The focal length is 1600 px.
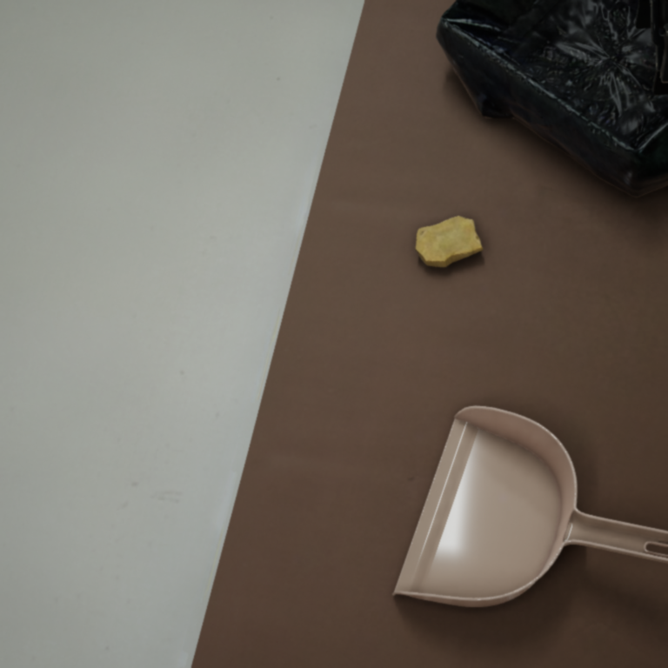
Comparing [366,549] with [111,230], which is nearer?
[366,549]

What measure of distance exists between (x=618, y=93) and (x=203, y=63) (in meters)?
0.539

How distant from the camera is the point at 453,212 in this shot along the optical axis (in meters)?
1.927

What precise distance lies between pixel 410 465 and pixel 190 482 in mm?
251

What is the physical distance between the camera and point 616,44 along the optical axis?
1.983m

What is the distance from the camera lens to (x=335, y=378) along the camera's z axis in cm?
184.5

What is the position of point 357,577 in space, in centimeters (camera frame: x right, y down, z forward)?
(2.5, 26.4, 173.2)

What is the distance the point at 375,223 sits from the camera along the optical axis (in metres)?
1.934

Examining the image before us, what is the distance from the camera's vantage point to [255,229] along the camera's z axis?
1956 millimetres

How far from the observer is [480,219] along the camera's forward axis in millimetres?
1918

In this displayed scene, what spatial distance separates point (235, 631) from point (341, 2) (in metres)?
0.853

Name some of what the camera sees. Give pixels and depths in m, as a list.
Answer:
- beige dustpan [519, 521]: 1.734 m

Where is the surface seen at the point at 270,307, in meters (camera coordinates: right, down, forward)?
(-0.075, -0.032, 1.903)

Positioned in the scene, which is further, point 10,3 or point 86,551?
point 10,3

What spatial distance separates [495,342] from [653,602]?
1.151ft

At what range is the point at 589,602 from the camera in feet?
5.531

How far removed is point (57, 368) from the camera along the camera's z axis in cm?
190.2

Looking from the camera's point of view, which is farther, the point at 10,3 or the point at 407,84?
the point at 10,3
